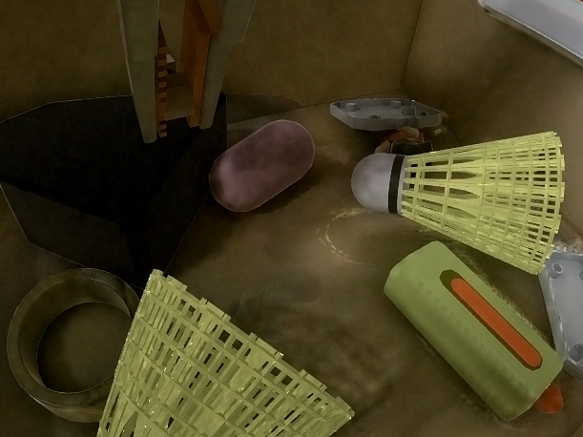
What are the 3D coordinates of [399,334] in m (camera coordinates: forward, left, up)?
(0.135, -0.037, -0.041)

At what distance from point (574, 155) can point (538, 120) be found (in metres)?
0.026

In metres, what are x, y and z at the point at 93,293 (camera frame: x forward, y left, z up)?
(0.130, 0.071, -0.027)

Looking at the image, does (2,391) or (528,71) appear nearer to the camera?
(2,391)

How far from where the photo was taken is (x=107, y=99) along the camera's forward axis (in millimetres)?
159

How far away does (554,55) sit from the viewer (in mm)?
148

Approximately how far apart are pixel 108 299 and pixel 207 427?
8.0 cm

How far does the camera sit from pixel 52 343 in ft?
0.396

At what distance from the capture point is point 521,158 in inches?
5.08

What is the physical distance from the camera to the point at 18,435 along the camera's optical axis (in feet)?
0.316

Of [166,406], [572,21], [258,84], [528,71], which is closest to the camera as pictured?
[166,406]

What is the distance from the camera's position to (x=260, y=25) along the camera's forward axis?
184 millimetres

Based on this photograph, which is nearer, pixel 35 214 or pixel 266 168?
pixel 35 214

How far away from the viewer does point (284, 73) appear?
0.212 meters

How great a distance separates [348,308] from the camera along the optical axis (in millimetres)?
142

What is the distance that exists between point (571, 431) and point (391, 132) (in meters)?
0.180

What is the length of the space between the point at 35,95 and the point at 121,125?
0.173ft
